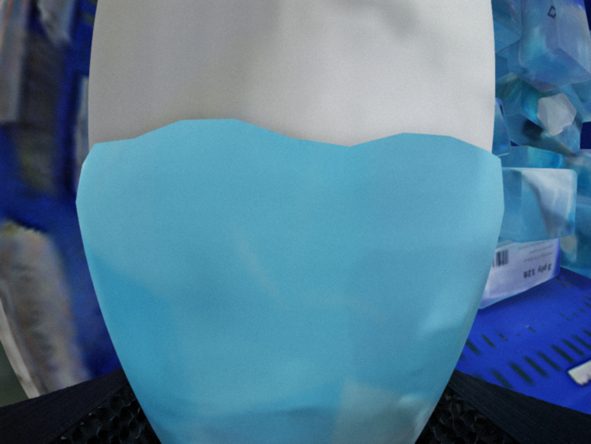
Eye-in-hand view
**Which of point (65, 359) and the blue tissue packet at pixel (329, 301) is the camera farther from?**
It's point (65, 359).

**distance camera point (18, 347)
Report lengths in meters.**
Maybe 0.083 m.

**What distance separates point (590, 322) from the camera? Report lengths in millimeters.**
It's about 190 mm away.

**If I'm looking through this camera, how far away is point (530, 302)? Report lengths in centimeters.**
Point (530, 302) sits about 26.5 cm away.

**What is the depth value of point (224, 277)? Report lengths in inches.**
Somewhere near 1.4 in.

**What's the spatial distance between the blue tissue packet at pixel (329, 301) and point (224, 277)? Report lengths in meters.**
The distance is about 0.014 m.

